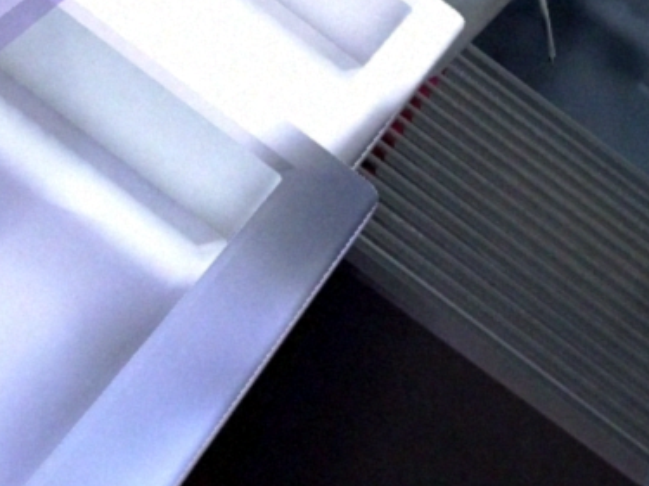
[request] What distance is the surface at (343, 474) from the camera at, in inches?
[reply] I'd say 62.9 inches.
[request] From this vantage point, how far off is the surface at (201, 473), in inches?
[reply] The depth is 50.2 inches.
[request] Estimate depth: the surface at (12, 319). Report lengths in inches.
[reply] The camera is 12.9 inches from the surface at (12, 319).
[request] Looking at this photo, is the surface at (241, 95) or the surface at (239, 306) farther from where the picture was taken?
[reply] The surface at (241, 95), it's more distant.
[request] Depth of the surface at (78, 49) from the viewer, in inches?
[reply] It's roughly 14.5 inches from the lens.
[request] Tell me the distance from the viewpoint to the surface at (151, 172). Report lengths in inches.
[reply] Maybe 14.7 inches.
